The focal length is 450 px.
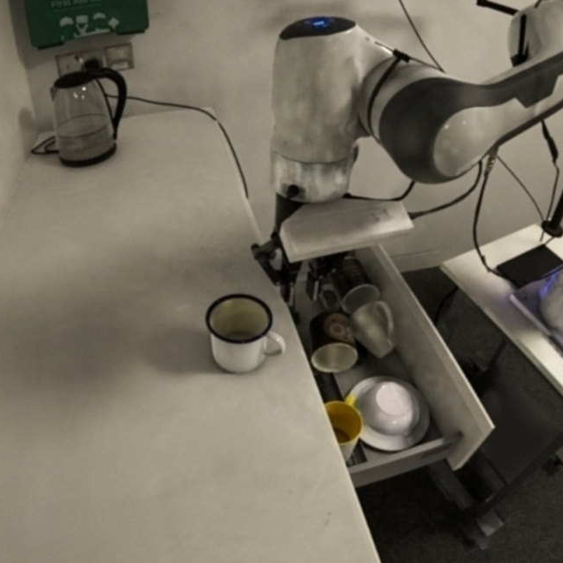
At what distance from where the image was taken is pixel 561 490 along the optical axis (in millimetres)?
1336

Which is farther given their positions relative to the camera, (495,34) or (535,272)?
(495,34)

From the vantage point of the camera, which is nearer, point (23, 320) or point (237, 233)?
point (23, 320)

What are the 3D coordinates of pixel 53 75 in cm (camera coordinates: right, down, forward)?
(-69.3, -63.1, 115.3)

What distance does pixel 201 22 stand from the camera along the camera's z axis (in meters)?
1.18

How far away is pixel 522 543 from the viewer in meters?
1.21

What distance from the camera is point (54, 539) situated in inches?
17.30

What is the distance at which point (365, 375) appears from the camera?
2.921 feet

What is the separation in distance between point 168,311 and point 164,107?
2.894 ft

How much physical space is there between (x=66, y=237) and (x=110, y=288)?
0.21m

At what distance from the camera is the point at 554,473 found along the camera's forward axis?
54.68 inches

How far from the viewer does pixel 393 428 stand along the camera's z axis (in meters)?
0.76

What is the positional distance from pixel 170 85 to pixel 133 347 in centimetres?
96.0

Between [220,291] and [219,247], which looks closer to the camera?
[220,291]

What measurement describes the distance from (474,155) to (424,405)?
1.961 feet

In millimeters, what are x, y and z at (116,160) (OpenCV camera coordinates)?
(-439, -322, 1114)

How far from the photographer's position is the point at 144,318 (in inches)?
28.25
